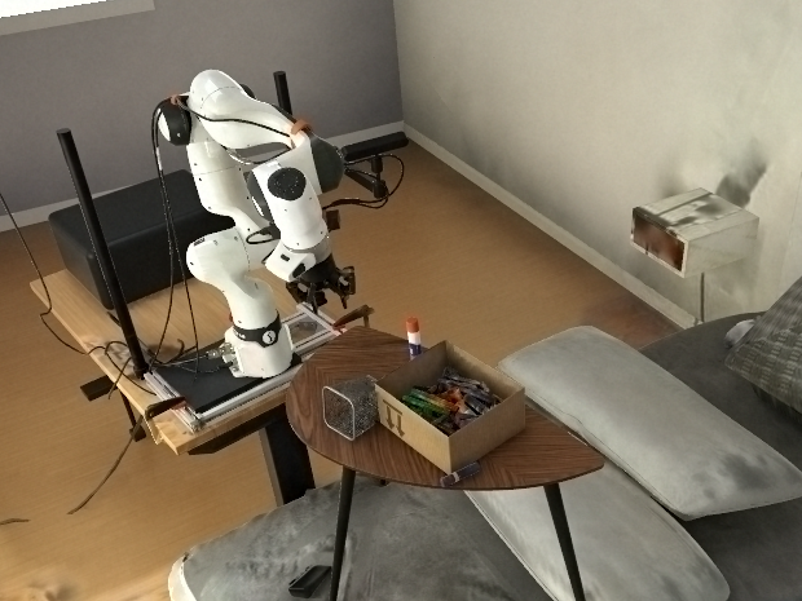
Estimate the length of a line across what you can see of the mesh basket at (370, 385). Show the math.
Real span ≈ 12.7 cm
Edges: (347, 380), (354, 440)
Span in pixels = sqrt((354 - 347)^2 + (440 - 380)^2) = 60 px
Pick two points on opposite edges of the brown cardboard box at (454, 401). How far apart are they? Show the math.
Real span ≈ 24.1 cm
Edges: (399, 437), (500, 372)
Span in pixels = sqrt((500 - 399)^2 + (437 - 372)^2) = 120 px
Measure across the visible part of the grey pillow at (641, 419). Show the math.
Real span ≈ 70.2 cm
Edges: (536, 342), (758, 506)
Span in pixels = sqrt((758 - 536)^2 + (506 - 342)^2) = 276 px
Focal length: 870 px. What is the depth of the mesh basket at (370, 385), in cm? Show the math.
Distance = focal length * real span / span in pixels = 870 * 12.7 / 60 = 184.2 cm
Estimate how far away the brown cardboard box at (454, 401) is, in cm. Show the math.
Distance = focal length * real span / span in pixels = 870 * 24.1 / 120 = 174.7 cm
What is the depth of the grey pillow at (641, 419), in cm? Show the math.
Distance = focal length * real span / span in pixels = 870 * 70.2 / 276 = 221.3 cm
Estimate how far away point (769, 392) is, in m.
2.367
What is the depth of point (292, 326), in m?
2.458
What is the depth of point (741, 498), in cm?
197.5
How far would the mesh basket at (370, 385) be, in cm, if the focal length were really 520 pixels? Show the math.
Distance = focal length * real span / span in pixels = 520 * 12.7 / 60 = 110.1 cm
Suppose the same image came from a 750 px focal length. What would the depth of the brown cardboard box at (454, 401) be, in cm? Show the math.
Distance = focal length * real span / span in pixels = 750 * 24.1 / 120 = 150.6 cm
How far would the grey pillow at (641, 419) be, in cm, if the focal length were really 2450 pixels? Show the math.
Distance = focal length * real span / span in pixels = 2450 * 70.2 / 276 = 623.2 cm
